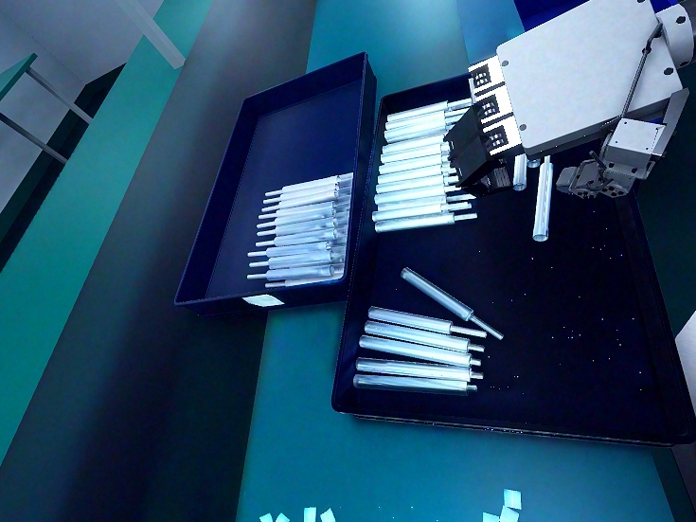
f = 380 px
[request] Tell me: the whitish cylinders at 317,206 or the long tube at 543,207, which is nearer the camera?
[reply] long tube
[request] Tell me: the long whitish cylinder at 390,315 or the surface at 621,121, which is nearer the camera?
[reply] surface at 621,121
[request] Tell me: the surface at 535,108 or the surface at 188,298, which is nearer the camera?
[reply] surface at 535,108
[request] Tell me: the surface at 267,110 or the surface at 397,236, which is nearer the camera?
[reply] surface at 397,236
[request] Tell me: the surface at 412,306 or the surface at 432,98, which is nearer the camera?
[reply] surface at 412,306
